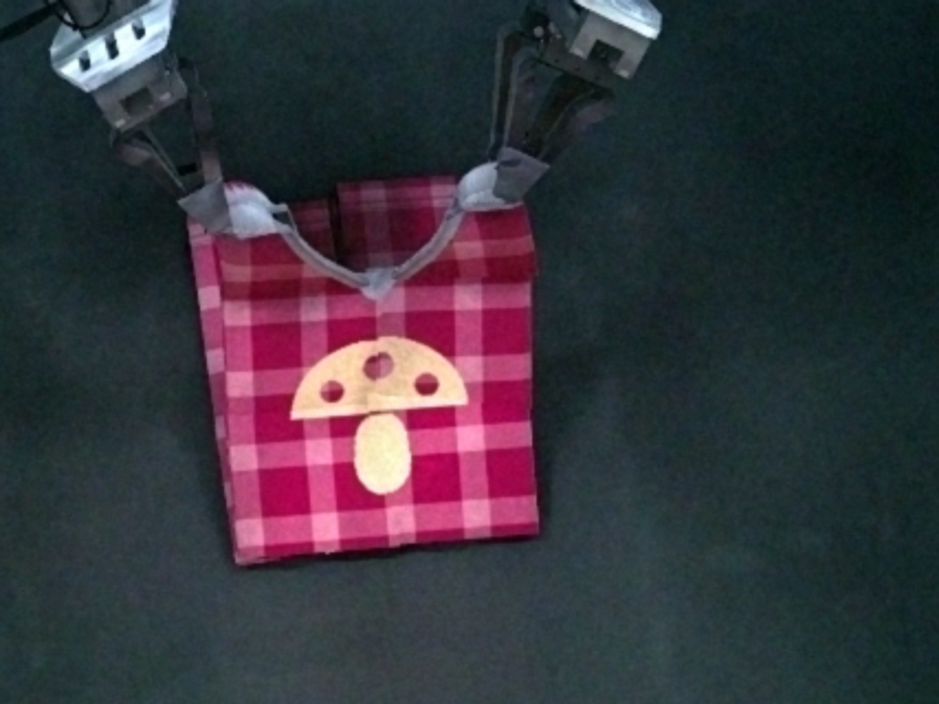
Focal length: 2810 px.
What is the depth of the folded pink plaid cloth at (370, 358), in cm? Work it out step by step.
Real size: about 17.8 cm
Opposite edges: (209, 376), (529, 342)
Size in pixels = sqrt((529 - 209)^2 + (376 - 342)^2) = 322 px
Distance = focal length * real size / size in pixels = 2810 * 17.8 / 322 = 155.3 cm
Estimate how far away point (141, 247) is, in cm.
157.3
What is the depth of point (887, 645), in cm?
148.2
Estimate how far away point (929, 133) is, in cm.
162.1
